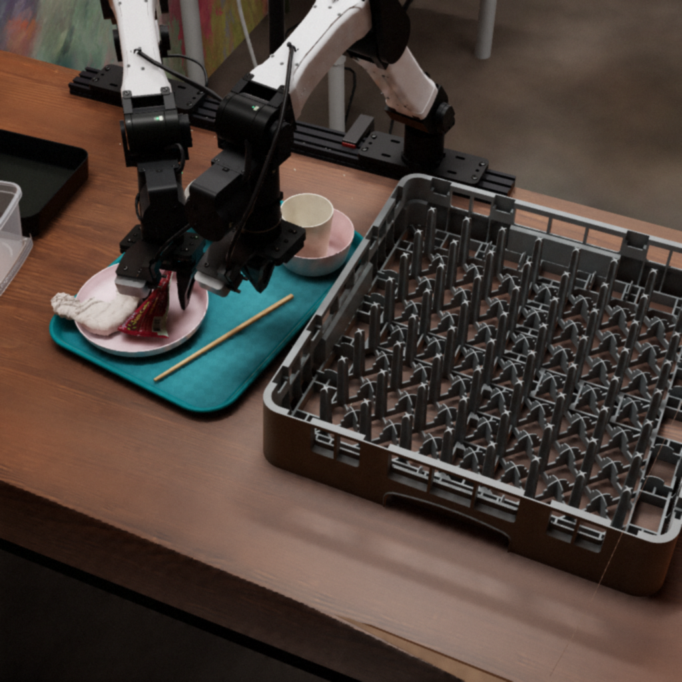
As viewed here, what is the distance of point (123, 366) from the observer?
1.453 meters

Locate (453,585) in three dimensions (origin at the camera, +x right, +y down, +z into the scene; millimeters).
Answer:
(126, 275, 1230)

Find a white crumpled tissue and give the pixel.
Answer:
(94, 316)

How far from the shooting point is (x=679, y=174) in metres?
2.976

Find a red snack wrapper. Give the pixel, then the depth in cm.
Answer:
(154, 313), 149.3 cm

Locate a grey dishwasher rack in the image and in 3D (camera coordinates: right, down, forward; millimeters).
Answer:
[313,443], at (-33, 121, 1294)

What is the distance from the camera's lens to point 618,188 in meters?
2.931

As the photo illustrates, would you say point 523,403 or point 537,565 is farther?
point 523,403

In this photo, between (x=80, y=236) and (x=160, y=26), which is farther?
(x=160, y=26)

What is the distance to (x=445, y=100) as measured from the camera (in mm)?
1632

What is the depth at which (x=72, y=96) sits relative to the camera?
1.901 meters

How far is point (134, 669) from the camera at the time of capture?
196.5cm

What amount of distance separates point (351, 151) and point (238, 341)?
0.439m

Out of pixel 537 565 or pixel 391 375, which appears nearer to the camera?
pixel 537 565

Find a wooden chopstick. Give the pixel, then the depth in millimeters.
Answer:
(206, 347), 1468 millimeters

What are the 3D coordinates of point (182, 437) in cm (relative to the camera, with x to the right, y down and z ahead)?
(-19.9, 12.1, 137.7)

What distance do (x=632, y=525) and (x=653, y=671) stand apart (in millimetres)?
173

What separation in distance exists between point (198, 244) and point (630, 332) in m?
0.578

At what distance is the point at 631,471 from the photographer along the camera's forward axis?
4.129 feet

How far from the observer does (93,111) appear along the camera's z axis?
6.136ft

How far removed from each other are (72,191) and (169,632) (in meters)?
0.839
